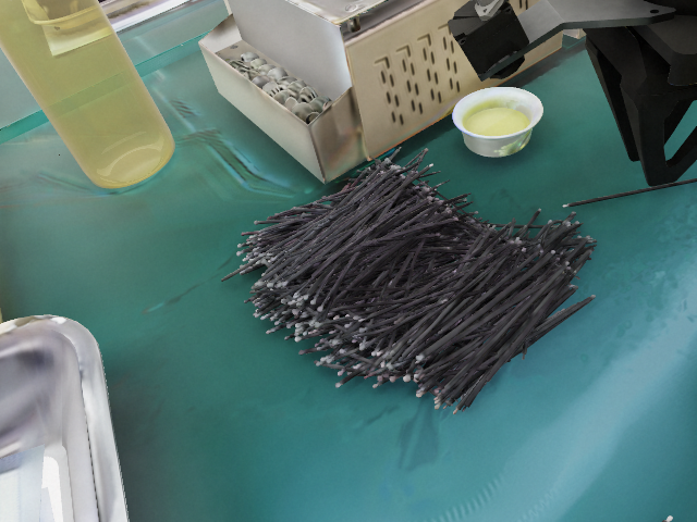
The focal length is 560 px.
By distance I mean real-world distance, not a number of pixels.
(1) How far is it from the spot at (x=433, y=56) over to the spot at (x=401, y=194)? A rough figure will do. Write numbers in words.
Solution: Ten centimetres
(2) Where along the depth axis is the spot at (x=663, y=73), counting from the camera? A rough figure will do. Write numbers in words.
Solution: Twenty-three centimetres
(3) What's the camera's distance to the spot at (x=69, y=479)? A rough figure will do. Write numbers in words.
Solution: Twenty-seven centimetres
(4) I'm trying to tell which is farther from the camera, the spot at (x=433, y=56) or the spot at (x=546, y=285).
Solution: The spot at (x=433, y=56)
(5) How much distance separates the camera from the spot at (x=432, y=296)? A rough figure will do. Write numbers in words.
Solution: Twenty-seven centimetres
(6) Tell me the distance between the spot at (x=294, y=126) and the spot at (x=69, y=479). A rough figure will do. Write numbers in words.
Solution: Twenty-three centimetres
